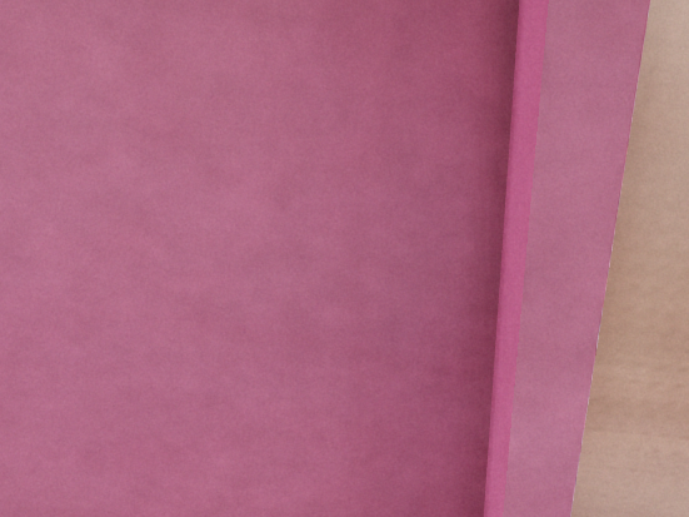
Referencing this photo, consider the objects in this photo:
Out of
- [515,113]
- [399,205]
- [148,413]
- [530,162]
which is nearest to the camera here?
[530,162]

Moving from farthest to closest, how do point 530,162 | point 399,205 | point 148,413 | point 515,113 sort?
point 148,413
point 399,205
point 515,113
point 530,162

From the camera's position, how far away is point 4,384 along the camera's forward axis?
18.1 cm

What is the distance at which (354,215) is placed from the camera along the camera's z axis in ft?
0.50

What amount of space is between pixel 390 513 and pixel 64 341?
63mm

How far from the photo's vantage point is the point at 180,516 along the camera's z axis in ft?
0.66

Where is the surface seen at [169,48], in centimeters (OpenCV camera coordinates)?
(-2.1, -2.5, 13.7)

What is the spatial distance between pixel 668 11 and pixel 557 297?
0.141 ft

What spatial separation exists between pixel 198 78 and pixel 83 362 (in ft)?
0.18

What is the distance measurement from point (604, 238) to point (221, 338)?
78 mm

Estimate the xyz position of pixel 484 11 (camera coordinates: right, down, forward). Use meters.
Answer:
(0.016, -0.028, 0.130)

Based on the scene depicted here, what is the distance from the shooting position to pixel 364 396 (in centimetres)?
17.7

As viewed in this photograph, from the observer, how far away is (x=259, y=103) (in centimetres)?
14.2

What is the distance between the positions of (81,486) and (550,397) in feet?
0.34

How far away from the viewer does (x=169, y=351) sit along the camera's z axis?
0.17 m

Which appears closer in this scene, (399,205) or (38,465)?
(399,205)

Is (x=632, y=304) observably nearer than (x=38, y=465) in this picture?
Yes

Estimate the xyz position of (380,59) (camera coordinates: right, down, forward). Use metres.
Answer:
(0.004, -0.023, 0.136)

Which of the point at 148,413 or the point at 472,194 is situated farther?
the point at 148,413

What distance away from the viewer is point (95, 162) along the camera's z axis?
0.492 ft

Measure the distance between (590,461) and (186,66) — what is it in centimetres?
9.7

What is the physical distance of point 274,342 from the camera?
0.558 ft

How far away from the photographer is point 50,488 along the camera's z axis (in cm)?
19.9
